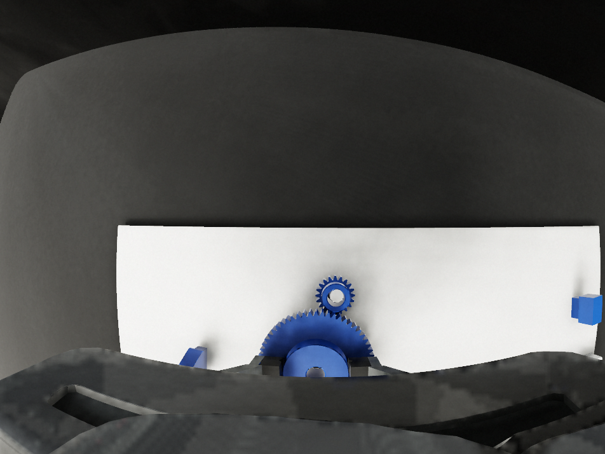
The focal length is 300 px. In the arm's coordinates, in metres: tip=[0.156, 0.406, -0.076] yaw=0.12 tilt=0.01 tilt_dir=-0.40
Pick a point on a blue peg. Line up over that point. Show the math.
Blue peg: at (586, 307)
Going straight down, the gripper lands at: (316, 364)
Gap right in the picture ~ 0.197 m
Gap up in the picture ~ 0.014 m
Picture right, in the arm's axes = (cos(yaw), sin(yaw)) = (cos(0.12), sin(0.12)) = (0.993, 0.120)
Picture up, in the arm's axes = (-sin(yaw), cos(yaw)) = (-0.120, 0.993)
Move = gap right * picture right + gap up * picture up = 0.197 * (0.993, 0.120) + 0.014 * (-0.120, 0.993) = (0.194, 0.038) m
New position = tip + move = (0.156, 0.406) + (0.194, 0.038) = (0.350, 0.444) m
Distance to move = sqrt(0.194**2 + 0.038**2) = 0.198 m
Lined up already (within 0.02 m)? 0.198 >= 0.02, so no
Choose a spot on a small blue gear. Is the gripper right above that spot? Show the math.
Small blue gear: at (328, 305)
Going straight down, the gripper lands at: (316, 364)
Gap right in the picture ~ 0.006 m
Gap up in the picture ~ 0.035 m
Picture right, in the arm's axes = (cos(yaw), sin(yaw)) = (cos(0.12), sin(0.12)) = (0.993, 0.120)
Picture up, in the arm's axes = (-sin(yaw), cos(yaw)) = (-0.120, 0.993)
Move = gap right * picture right + gap up * picture up = 0.006 * (0.993, 0.120) + 0.035 * (-0.120, 0.993) = (0.002, 0.035) m
New position = tip + move = (0.156, 0.406) + (0.002, 0.035) = (0.158, 0.441) m
Distance to move = sqrt(0.002**2 + 0.035**2) = 0.035 m
Lined up (within 0.02 m)? 0.035 >= 0.02, so no
